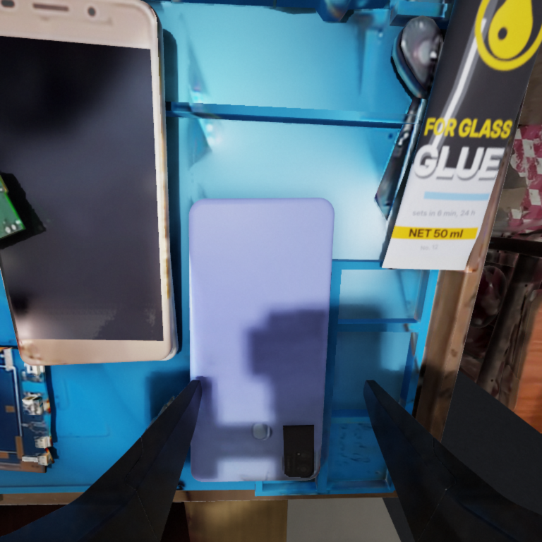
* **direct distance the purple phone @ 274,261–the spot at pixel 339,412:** 10.6 cm
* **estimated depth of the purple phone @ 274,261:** 11.2 cm
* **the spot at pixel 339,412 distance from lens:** 14.5 cm
